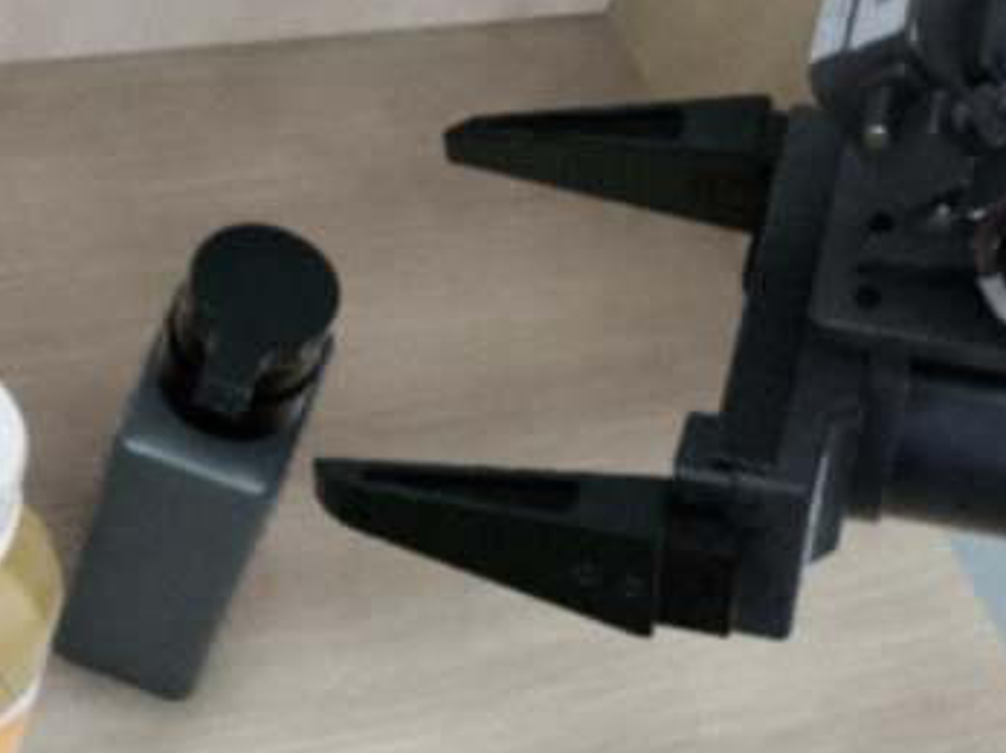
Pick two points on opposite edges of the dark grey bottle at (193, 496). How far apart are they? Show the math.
Physical size ≈ 4.1 cm
Opposite edges: (101, 463), (269, 524)
Size in the image = √((269 - 101)² + (524 - 463)²) = 179 px
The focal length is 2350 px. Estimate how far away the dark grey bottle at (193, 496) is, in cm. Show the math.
Distance = focal length · physical size / size in the image = 2350 · 4.1 / 179 = 53.8 cm
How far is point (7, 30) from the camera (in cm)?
72.1
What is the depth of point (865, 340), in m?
0.456
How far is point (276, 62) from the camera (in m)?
0.764
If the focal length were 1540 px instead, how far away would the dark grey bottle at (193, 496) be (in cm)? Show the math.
Distance = focal length · physical size / size in the image = 1540 · 4.1 / 179 = 35.3 cm
